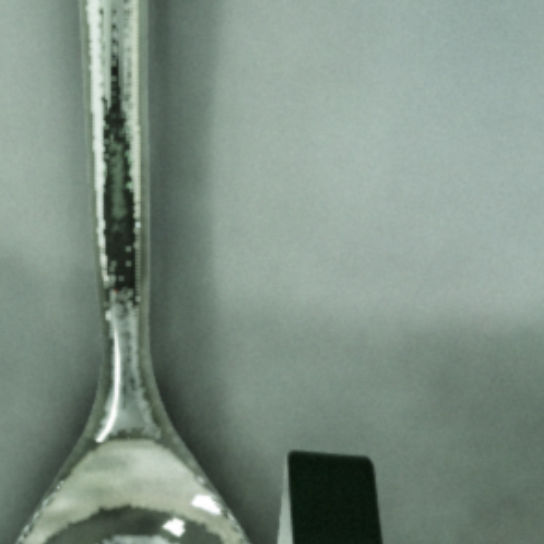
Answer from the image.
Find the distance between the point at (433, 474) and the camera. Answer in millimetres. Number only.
144

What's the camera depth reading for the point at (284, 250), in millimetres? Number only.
127

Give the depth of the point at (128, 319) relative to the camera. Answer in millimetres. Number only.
116

